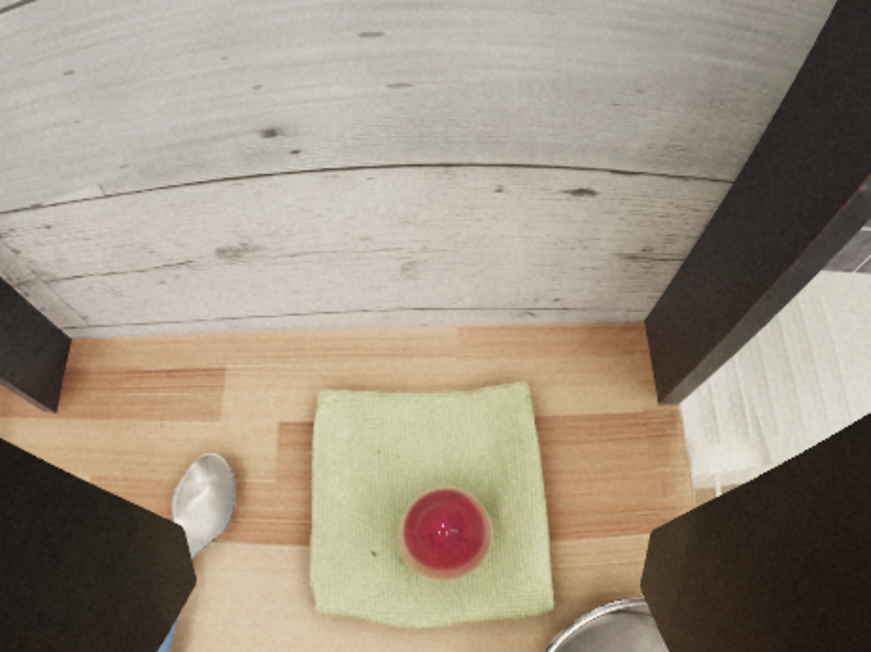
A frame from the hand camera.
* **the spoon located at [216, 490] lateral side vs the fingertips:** left
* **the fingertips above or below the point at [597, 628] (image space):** above
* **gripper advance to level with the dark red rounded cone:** 11.2 cm
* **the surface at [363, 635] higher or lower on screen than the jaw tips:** lower
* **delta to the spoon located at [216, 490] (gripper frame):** left 10.5 cm, down 8.0 cm and forward 16.0 cm
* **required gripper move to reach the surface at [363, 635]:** left 3.1 cm, down 13.2 cm and forward 12.2 cm
